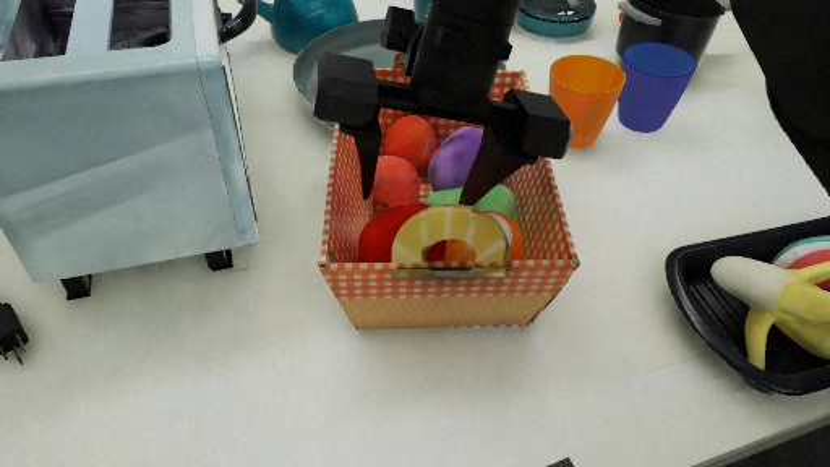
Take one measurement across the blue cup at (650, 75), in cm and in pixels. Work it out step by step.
True size ≈ 10.1 cm
Opposite edges: (625, 127), (667, 44)
Size in pixels = sqrt((667 - 625)^2 + (127 - 44)^2) = 93 px
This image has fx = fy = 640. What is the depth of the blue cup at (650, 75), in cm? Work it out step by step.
Distance from the camera = focal length * true size / size in pixels = 640 * 10.1 / 93 = 69.5 cm
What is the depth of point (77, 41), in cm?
48.0
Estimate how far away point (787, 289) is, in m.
0.478
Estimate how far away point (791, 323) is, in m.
0.482
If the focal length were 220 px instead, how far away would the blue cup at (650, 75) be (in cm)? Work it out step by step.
Distance from the camera = focal length * true size / size in pixels = 220 * 10.1 / 93 = 23.9 cm
